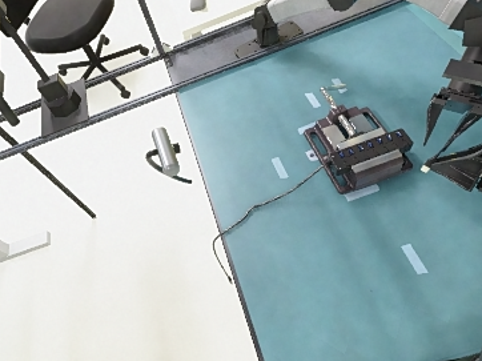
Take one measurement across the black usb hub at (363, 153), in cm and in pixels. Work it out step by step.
True size ≈ 17.0 cm
Edge pixels: (330, 166), (410, 137)
Apparent size = √((410 - 330)² + (166 - 137)²) = 85 px
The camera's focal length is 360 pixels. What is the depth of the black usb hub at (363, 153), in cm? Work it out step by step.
Depth = focal length · true size / apparent size = 360 · 17.0 / 85 = 72.0 cm
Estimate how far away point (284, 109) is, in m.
0.935
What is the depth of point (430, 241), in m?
0.686
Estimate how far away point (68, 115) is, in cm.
110.7
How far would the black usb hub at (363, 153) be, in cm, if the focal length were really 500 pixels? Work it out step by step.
Depth = focal length · true size / apparent size = 500 · 17.0 / 85 = 100.0 cm
